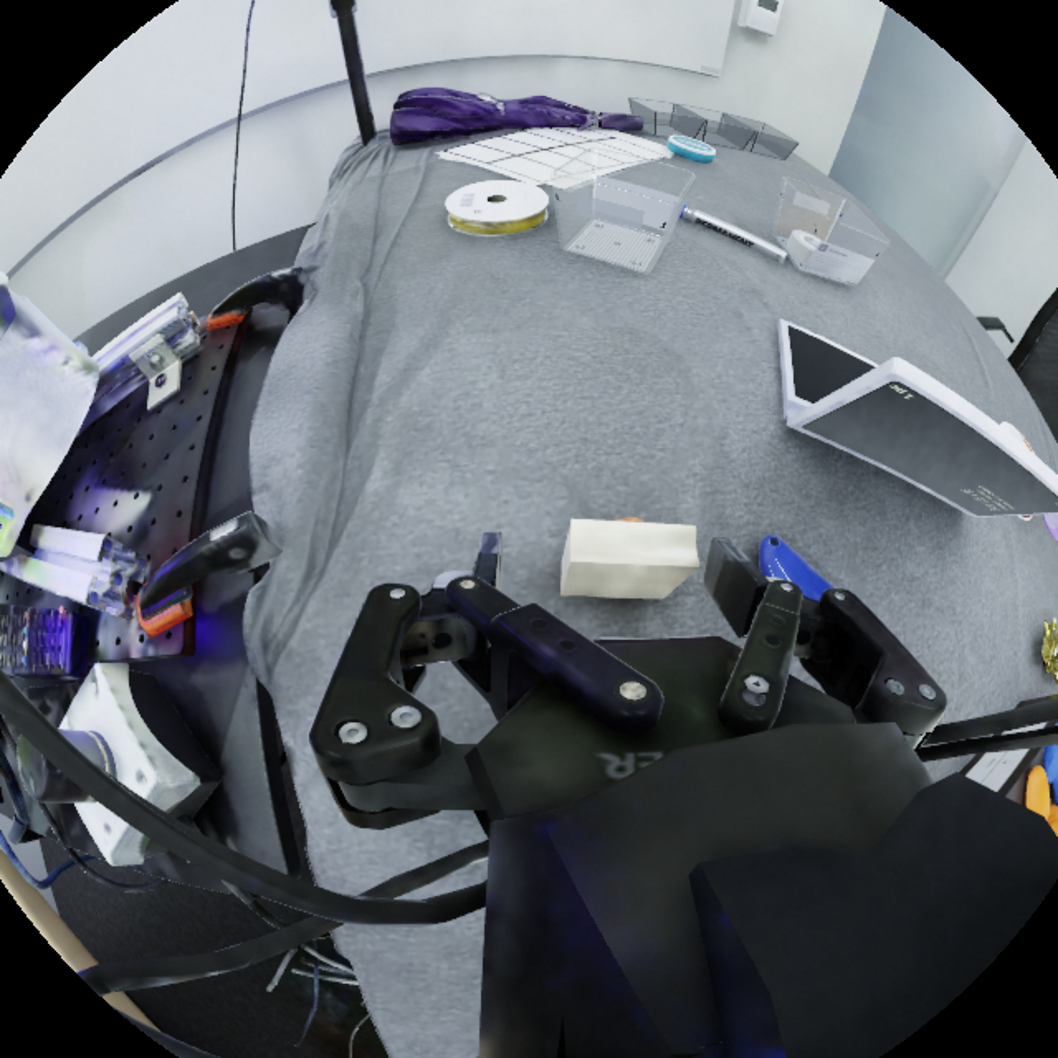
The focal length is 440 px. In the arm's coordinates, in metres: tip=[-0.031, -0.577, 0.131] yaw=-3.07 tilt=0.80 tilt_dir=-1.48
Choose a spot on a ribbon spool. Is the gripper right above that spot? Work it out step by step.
Ribbon spool: at (475, 207)
Going straight down, the gripper lands at: (591, 575)
Gap right in the image ≈ -0.088 m
Gap up in the image ≈ 0.343 m
Image right, in the arm's axes = (cos(yaw), sin(yaw)) = (cos(-3.07), sin(-3.07)) = (-0.997, -0.072)
Image up, in the arm's axes = (-sin(yaw), cos(yaw)) = (0.072, -0.997)
Move = gap right × image right + gap up × image up = -0.088 × (-0.997, -0.072) + 0.343 × (0.072, -0.997) = (0.112, -0.336) m
New position = tip + move = (-0.031, -0.577) + (0.112, -0.336) = (0.081, -0.913) m
Length of the move = √(0.112² + (-0.336)²) = 0.354 m
Lined up (within 0.02 m)? 0.354 ≥ 0.02, so no
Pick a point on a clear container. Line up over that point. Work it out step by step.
Clear container: at (612, 195)
Going straight down, the gripper lands at: (591, 575)
Gap right in the image ≈ 0.025 m
Gap up in the image ≈ 0.260 m
Image right, in the arm's axes = (cos(yaw), sin(yaw)) = (cos(-3.07), sin(-3.07)) = (-0.997, -0.072)
Image up, in the arm's axes = (-sin(yaw), cos(yaw)) = (0.072, -0.997)
Move = gap right × image right + gap up × image up = 0.025 × (-0.997, -0.072) + 0.260 × (0.072, -0.997) = (-0.006, -0.261) m
New position = tip + move = (-0.031, -0.577) + (-0.006, -0.261) = (-0.037, -0.838) m
Length of the move = √((-0.006)² + (-0.261)²) = 0.261 m
Lined up already (within 0.02 m)? 0.261 ≥ 0.02, so no
